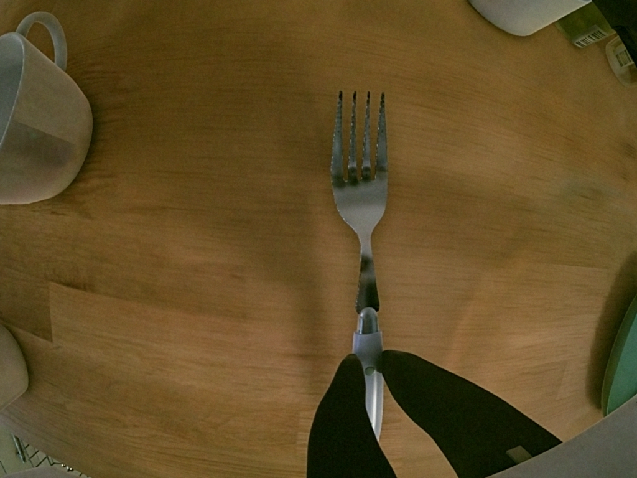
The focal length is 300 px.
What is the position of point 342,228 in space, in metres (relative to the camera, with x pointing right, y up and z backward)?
(0.014, 0.006, -0.175)

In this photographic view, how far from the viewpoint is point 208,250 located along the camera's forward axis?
0.170m

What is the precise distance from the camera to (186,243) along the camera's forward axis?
16.9 cm

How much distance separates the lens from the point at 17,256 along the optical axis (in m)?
0.159

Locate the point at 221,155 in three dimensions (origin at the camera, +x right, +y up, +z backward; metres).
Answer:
(-0.057, 0.049, -0.169)

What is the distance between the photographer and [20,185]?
110 millimetres

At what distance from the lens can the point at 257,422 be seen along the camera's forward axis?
0.175 metres

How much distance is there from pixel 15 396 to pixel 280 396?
242 millimetres

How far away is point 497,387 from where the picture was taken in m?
0.186

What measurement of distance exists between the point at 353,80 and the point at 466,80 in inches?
3.31

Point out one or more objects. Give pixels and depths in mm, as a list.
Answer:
- fork [364, 213]: 142 mm

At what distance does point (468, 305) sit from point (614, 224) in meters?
0.194

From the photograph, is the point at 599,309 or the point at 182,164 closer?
the point at 182,164

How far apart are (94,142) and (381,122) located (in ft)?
0.615

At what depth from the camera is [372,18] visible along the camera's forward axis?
172mm

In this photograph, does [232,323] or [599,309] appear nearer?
[232,323]

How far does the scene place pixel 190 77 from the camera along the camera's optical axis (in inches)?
6.53

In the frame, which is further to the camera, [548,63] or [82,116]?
[548,63]
